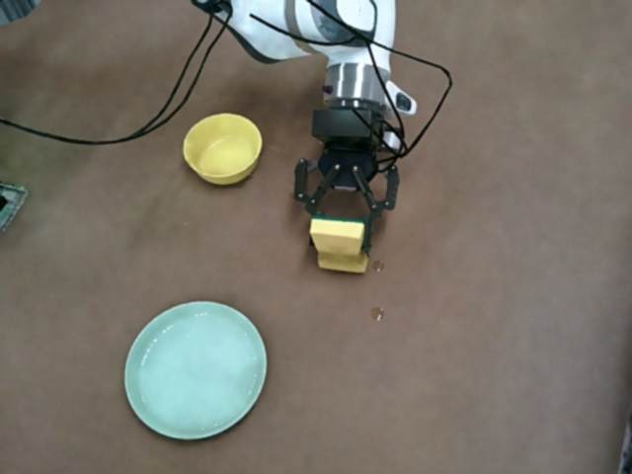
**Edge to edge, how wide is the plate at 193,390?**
Around 18.4 centimeters

